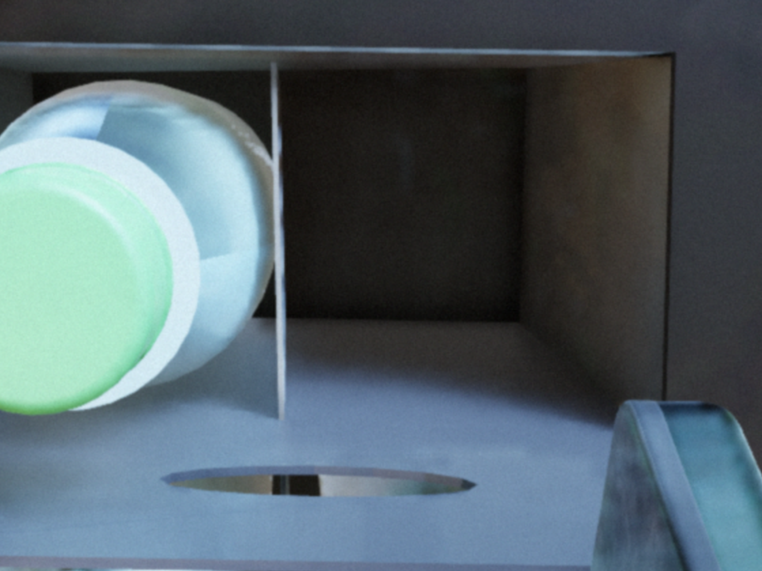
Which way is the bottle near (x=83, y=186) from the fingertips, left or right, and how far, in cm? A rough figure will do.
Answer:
left 2 centimeters
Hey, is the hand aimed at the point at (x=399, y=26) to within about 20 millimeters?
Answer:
no
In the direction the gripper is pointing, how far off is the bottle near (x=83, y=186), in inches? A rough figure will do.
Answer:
2 inches
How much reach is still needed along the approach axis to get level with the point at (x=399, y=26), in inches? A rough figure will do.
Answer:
8 inches
